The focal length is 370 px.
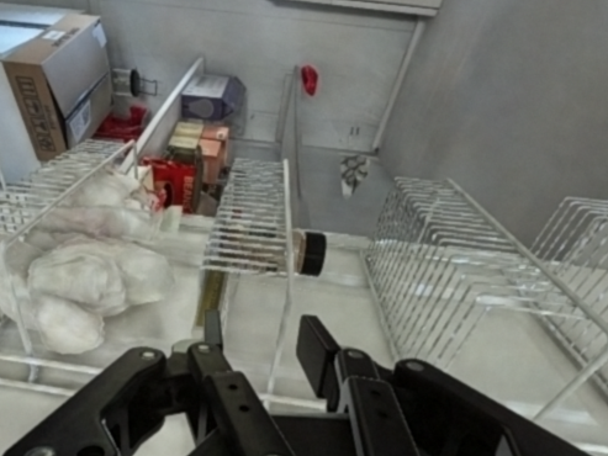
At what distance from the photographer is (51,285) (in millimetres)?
251

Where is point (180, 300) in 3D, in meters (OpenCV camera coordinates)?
(-0.145, 0.085, 0.379)

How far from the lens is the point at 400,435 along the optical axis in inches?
3.25

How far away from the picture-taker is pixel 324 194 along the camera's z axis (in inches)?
57.91

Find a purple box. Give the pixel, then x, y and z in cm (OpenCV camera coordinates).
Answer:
(212, 105), at (-33.2, -36.5, 124.6)

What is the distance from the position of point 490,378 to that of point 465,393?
0.310 m

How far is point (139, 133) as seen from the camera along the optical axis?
1.439 meters

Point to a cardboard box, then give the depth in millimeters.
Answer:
(47, 84), 934 millimeters

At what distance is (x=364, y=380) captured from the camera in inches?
4.08

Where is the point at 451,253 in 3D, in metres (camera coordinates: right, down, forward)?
(0.197, 0.056, 0.619)

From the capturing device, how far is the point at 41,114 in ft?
3.187

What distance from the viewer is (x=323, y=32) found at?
5.197ft

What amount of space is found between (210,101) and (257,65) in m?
0.440

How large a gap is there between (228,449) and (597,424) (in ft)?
1.376

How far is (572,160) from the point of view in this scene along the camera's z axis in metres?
0.966
